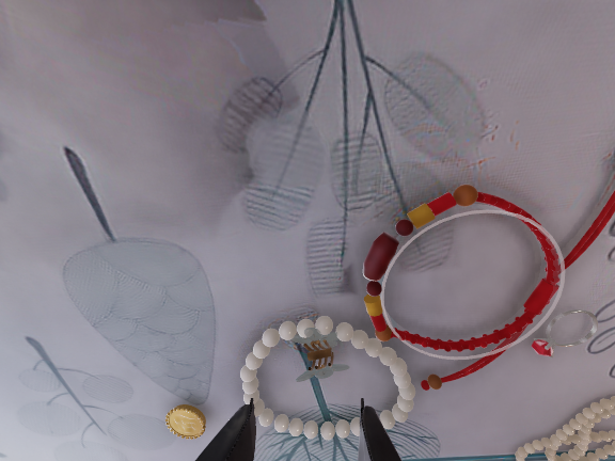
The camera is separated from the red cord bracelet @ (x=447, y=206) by 6.8cm.
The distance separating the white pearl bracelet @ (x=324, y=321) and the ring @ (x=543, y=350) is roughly 8.5cm.
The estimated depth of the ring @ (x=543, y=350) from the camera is 8.6cm.
